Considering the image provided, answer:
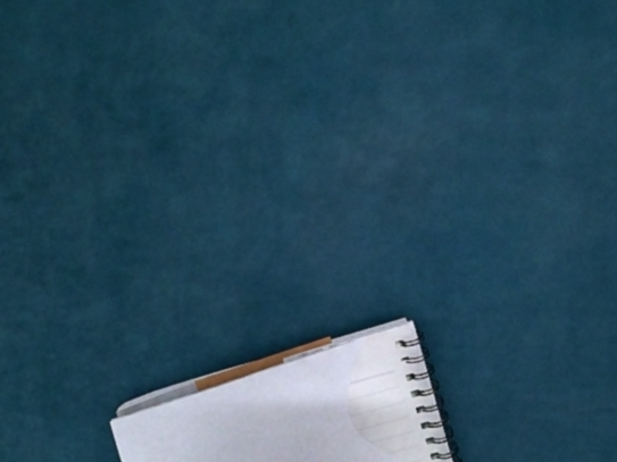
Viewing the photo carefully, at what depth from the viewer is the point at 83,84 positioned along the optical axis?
23.2cm

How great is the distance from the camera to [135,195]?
236 mm

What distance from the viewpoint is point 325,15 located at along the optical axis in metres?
0.22

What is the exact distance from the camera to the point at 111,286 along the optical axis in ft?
0.79

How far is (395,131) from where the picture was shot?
0.747ft

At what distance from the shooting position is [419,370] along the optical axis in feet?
0.74

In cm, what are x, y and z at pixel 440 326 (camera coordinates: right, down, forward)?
(6.4, 4.7, 23.6)

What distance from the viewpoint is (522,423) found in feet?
0.79

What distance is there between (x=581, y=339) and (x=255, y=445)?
165 mm

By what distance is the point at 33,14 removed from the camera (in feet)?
0.75

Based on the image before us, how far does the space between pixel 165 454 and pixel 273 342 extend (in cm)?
7.3

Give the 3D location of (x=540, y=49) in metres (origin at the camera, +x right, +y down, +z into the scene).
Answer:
(0.102, -0.079, 0.221)

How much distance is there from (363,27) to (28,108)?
15.9 centimetres

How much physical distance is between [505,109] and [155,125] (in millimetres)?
160

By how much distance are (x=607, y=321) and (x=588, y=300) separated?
0.048 ft

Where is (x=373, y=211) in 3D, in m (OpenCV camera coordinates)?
(0.030, -0.009, 0.232)

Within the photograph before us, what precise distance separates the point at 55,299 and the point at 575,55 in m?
0.27

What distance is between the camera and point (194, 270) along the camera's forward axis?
23.9 cm
